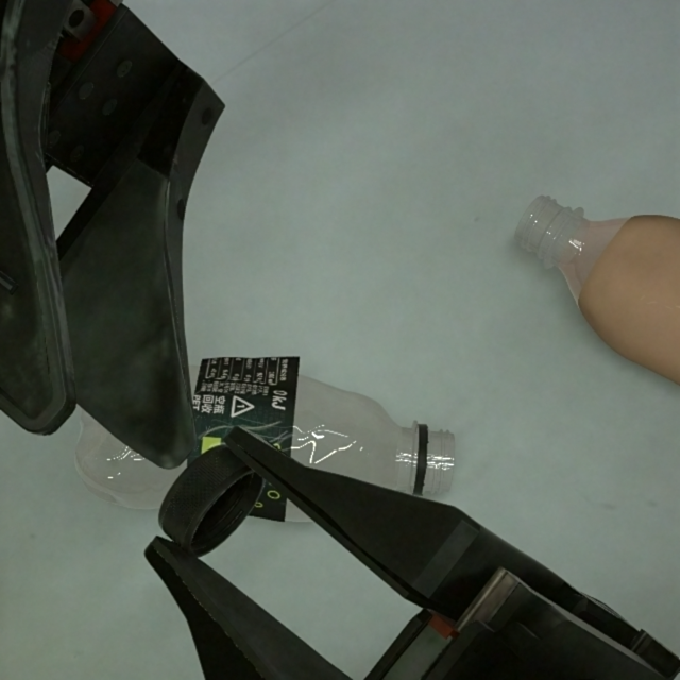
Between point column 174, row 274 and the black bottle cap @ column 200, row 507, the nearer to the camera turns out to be the black bottle cap @ column 200, row 507.
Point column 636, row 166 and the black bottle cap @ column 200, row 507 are 43.4 cm apart.
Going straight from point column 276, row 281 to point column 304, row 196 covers 5.4 cm.
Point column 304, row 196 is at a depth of 71.0 cm.
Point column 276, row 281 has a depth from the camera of 68.0 cm.
